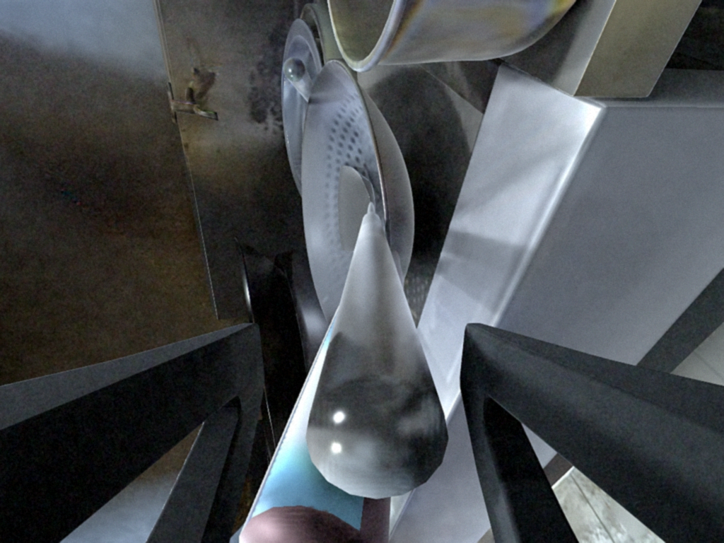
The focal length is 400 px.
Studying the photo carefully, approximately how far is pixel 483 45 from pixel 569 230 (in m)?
0.107

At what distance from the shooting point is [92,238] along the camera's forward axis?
104.0 centimetres

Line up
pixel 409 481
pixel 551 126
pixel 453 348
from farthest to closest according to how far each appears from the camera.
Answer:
pixel 453 348, pixel 551 126, pixel 409 481

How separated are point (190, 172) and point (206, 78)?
0.208 metres

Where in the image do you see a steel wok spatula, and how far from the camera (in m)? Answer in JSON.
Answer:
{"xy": [388, 441], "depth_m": 0.056}

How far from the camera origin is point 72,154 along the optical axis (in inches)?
35.33

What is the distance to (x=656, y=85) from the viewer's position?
0.683ft

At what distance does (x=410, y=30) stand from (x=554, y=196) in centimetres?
10.8

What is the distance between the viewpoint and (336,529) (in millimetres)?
69

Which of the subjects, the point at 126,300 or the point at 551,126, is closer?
the point at 551,126

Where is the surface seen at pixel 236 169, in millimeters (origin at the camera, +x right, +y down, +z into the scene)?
(-289, -235, 925)

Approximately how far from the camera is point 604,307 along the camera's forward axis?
0.932 feet

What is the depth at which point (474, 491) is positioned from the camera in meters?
0.492

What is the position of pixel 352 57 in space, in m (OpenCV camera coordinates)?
(-0.004, -0.100, 0.188)

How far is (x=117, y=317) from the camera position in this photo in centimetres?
123.2

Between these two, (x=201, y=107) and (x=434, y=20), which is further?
(x=201, y=107)

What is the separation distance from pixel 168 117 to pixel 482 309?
0.899 metres

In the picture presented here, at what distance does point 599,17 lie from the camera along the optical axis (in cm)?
15.2
